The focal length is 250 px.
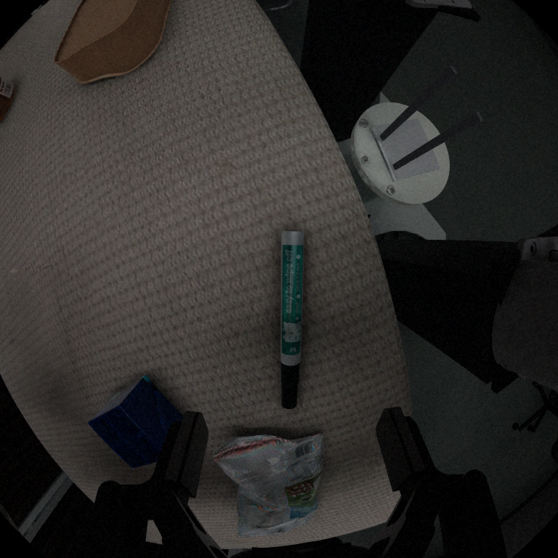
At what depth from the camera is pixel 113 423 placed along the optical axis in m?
0.155

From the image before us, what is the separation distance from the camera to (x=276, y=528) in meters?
0.201

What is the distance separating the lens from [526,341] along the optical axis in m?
0.152

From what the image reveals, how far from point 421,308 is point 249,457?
338 millimetres

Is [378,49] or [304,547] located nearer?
[378,49]

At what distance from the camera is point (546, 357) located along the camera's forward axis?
0.126 meters

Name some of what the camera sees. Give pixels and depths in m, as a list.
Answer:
- blue box (135, 419): 0.157 m
- marker (295, 298): 0.179 m

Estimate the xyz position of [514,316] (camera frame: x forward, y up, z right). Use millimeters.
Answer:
(169, -37, 235)

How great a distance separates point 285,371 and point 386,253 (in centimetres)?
41.7

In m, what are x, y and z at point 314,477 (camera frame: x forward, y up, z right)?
(0.205, -0.210, 0.038)

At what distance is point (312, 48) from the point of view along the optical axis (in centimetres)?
34.4

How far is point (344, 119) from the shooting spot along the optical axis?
21.96 inches

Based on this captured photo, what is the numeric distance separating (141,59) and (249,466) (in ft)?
1.354

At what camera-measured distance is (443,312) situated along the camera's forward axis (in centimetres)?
29.9

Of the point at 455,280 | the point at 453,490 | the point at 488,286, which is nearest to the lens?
the point at 453,490

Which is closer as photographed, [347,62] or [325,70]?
[347,62]

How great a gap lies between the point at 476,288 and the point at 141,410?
0.351 metres

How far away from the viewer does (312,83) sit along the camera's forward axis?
1.470ft
